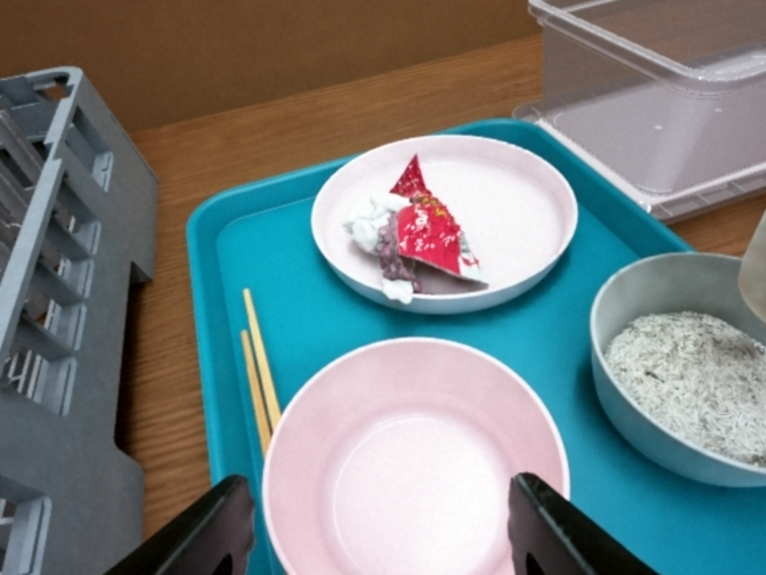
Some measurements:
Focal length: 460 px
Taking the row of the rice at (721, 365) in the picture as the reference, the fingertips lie below it.
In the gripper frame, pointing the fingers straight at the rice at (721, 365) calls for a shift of 15.8 centimetres to the right and 3.6 centimetres down.
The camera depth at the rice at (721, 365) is 21.3 centimetres.
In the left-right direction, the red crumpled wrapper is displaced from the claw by 2.9 centimetres to the right.
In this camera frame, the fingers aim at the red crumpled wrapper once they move up.
